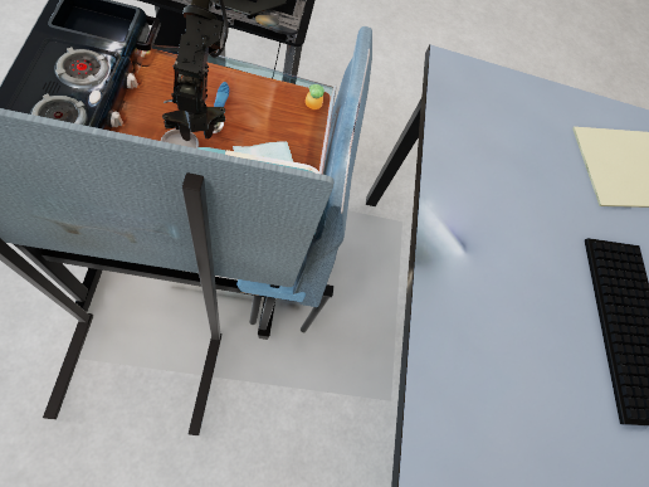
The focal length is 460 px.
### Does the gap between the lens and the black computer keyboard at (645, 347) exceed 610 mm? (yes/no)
Yes

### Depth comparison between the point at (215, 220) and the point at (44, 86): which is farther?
The point at (44, 86)

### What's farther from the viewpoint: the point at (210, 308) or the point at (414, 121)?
The point at (414, 121)

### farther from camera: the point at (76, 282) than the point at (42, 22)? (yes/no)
Yes

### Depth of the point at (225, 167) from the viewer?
Approx. 541 mm

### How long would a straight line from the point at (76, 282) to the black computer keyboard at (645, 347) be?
Approx. 1346 mm

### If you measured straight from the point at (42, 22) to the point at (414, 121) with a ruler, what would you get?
Approx. 857 mm

